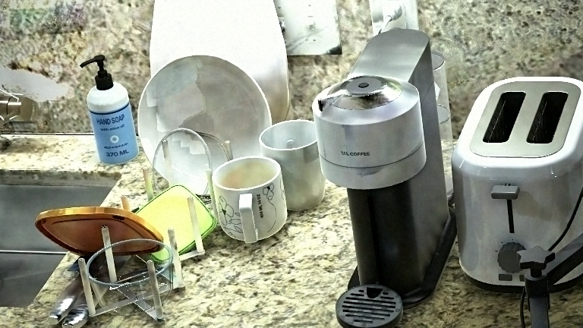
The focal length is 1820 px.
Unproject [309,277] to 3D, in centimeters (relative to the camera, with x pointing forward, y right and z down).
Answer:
(251.8, 2.5, 15.7)

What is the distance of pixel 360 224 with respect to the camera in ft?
7.808

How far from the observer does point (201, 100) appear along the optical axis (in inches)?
109.32

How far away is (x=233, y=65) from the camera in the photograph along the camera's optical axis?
2.713 meters

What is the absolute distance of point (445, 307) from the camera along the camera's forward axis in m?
2.405

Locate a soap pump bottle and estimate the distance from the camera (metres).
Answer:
[115, 123], 2.859 metres

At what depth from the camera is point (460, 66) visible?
2759 mm

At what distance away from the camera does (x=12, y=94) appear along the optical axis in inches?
115.80

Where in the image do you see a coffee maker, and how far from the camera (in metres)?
[392, 190], 2.346 metres

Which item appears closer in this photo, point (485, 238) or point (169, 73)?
point (485, 238)

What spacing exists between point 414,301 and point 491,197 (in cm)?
19.7

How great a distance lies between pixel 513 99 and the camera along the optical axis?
8.215 ft

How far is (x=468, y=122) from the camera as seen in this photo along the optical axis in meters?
2.442

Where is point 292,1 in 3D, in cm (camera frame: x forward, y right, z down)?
(277.7, 0.2, -24.8)

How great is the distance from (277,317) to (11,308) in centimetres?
39.2

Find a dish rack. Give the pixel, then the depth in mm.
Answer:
(176, 279), 2541 mm

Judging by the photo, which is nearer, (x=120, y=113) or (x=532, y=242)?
(x=532, y=242)

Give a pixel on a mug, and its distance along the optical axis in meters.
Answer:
(241, 211), 2.544 meters

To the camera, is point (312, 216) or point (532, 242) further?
point (312, 216)

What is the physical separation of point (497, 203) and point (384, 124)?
197 mm

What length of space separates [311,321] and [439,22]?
562mm
